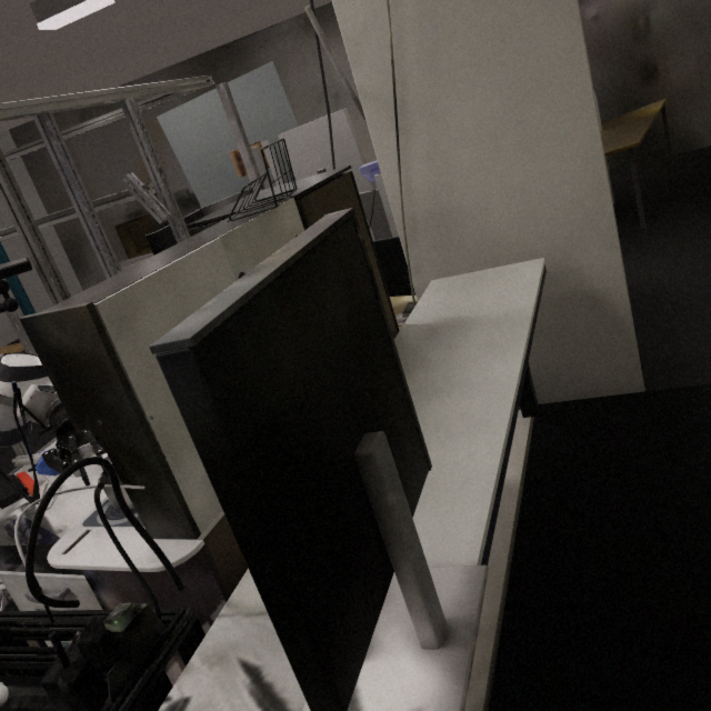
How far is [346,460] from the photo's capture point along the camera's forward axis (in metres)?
0.624

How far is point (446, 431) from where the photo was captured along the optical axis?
3.792 feet

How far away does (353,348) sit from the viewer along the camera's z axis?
68.4cm

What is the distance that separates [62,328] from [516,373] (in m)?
0.792

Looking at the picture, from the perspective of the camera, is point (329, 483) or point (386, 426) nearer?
point (329, 483)

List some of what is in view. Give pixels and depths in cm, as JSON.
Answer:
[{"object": "dark rectangular panel", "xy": [329, 553], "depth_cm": 56.4}]

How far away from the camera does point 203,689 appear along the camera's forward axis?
0.774 meters

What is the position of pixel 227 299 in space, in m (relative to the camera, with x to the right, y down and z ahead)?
(-0.096, -0.042, 0.505)

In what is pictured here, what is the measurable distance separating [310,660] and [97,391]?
1.787 ft

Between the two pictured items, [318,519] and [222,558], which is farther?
[222,558]

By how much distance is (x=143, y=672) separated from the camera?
82.9cm

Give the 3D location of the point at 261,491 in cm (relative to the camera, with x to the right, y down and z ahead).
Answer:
(-6.7, 9.7, 48.3)

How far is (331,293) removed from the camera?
65.4 centimetres

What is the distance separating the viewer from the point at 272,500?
49.5 centimetres

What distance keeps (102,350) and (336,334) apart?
0.394 meters

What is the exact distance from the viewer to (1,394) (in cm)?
125.5

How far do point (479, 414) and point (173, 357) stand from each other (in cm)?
81.1

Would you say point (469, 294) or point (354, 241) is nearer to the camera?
point (354, 241)
